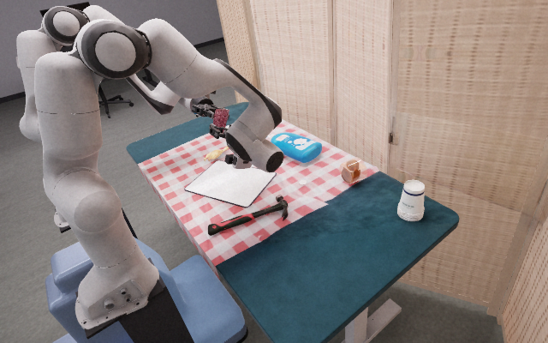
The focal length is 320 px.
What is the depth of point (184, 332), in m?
1.027
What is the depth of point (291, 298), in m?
0.822
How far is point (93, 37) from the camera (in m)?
0.564
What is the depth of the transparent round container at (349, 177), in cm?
112.6
